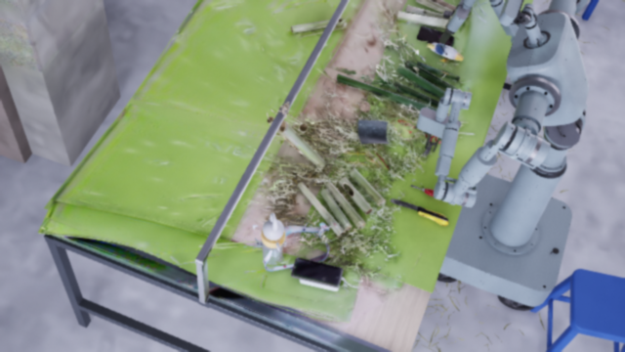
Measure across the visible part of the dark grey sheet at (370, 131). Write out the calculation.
Real size: about 11.4 cm
Opposite edges: (358, 132), (386, 131)
Apparent size = sqrt((386 - 358)^2 + (132 - 131)^2) = 28 px
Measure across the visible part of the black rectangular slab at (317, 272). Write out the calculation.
Real size: about 17.4 cm
Opposite edges: (293, 266), (341, 278)
Apparent size = sqrt((341 - 293)^2 + (278 - 266)^2) = 49 px
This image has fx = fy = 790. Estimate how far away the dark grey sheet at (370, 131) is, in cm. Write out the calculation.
Distance = focal length * real size / apparent size = 790 * 11.4 / 28 = 321.6 cm
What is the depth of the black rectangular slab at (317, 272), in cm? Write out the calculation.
Distance = focal length * real size / apparent size = 790 * 17.4 / 49 = 280.5 cm
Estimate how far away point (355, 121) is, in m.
3.194
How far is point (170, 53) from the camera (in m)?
3.333
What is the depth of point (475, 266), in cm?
332.6
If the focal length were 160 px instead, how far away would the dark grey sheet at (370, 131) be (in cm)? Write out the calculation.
Distance = focal length * real size / apparent size = 160 * 11.4 / 28 = 65.1 cm
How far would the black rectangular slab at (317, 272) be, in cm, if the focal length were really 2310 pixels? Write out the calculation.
Distance = focal length * real size / apparent size = 2310 * 17.4 / 49 = 820.3 cm
